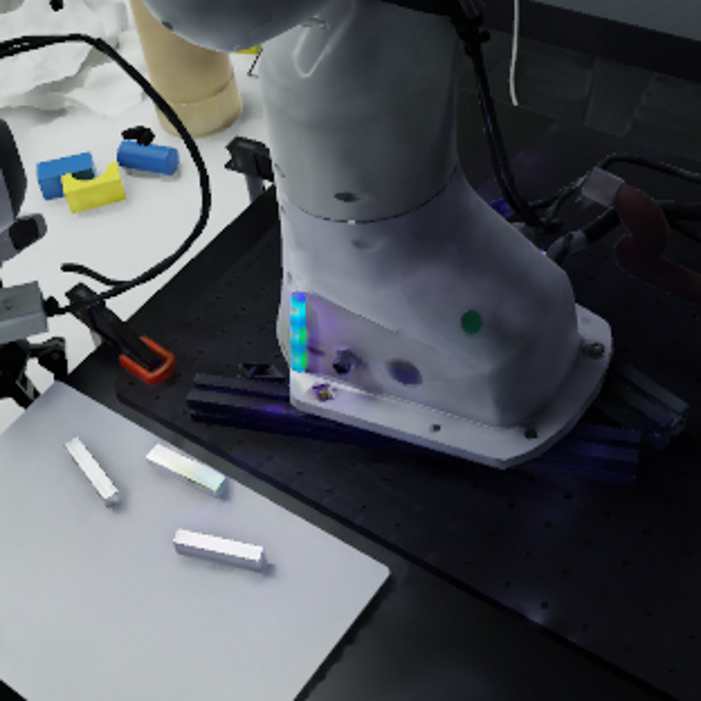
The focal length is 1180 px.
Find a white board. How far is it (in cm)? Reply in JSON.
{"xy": [189, 697], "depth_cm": 69.5}
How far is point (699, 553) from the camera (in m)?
0.696
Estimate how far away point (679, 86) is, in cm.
224.0
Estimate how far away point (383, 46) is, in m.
0.619
